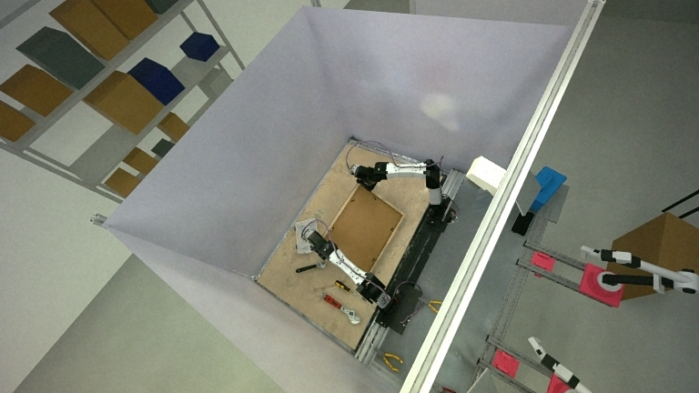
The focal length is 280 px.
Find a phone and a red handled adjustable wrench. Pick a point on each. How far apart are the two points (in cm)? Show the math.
Phone: pixel (521, 221), depth ≈ 149.4 cm
Red handled adjustable wrench: pixel (330, 300), depth ≈ 151.6 cm
Difference in the image plane ≈ 110.5 cm
Depth difference = 151.6 - 149.4 = 2.2 cm
Straight-line distance = √(difference in the image plane² + depth difference²) = √(110.5² + 2.2²) = 110.5 cm
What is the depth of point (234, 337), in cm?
67.5
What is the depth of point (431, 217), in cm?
161.3
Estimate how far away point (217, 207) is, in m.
1.28
